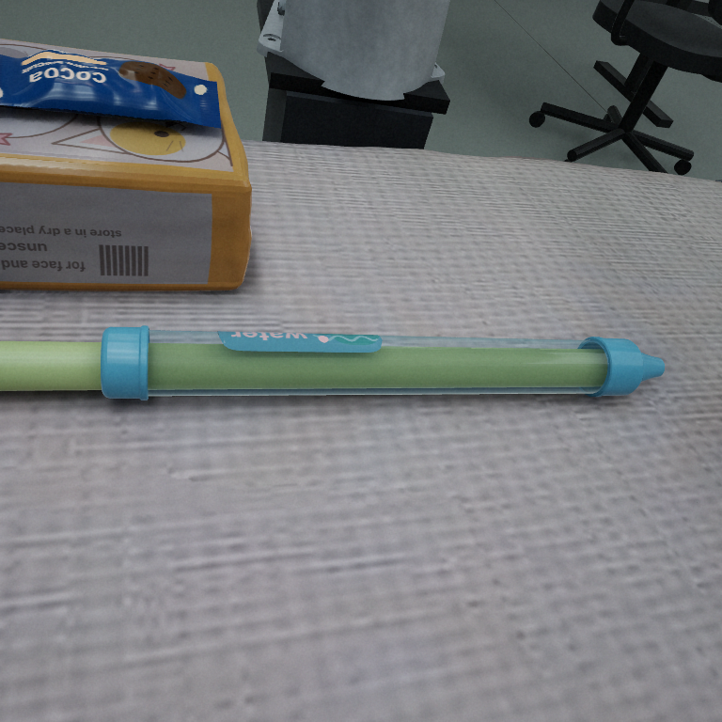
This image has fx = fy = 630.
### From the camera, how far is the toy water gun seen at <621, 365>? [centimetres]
Around 35.0cm.

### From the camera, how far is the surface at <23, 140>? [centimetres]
Around 29.5cm.

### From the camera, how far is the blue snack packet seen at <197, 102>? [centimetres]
Around 34.4cm.

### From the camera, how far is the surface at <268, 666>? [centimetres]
Around 23.0cm.

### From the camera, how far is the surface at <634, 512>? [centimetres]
Around 31.8cm.

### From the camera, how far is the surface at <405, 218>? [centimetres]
Around 46.0cm.

